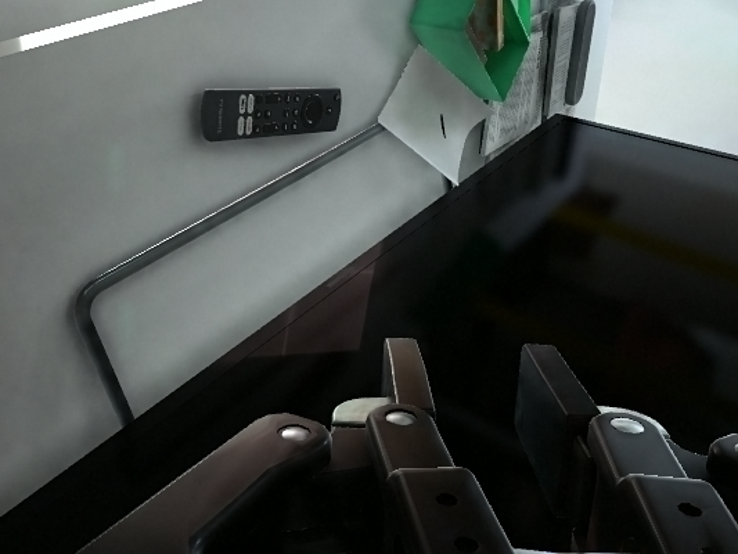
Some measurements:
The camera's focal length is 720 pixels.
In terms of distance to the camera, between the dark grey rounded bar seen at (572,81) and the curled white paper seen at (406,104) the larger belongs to the dark grey rounded bar.
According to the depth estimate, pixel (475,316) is 620 millimeters from the camera.
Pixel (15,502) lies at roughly 501 millimeters from the camera.
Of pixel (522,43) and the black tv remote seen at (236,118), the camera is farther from pixel (522,43).
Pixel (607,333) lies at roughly 601 millimeters from the camera.
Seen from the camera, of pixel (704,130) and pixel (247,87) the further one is pixel (704,130).
